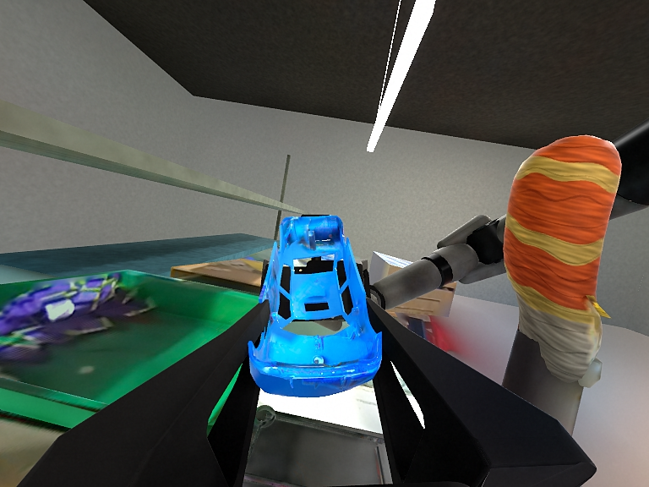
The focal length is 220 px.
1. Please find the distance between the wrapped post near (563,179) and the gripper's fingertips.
14.0 cm
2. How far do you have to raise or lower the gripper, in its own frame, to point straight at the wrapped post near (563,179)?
up by 5.9 cm
